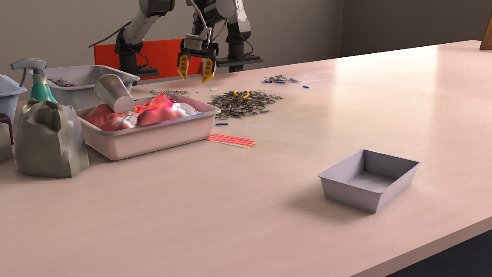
- For a two-finger grasp, how wide is the grey green plastic bag at pixel x=40, y=136? (in mm)
- Approx. 134 mm.
- Camera-wise, the grey green plastic bag at pixel x=40, y=136 or the red striped rectangle at pixel x=233, y=140, which is closer?
- The grey green plastic bag.
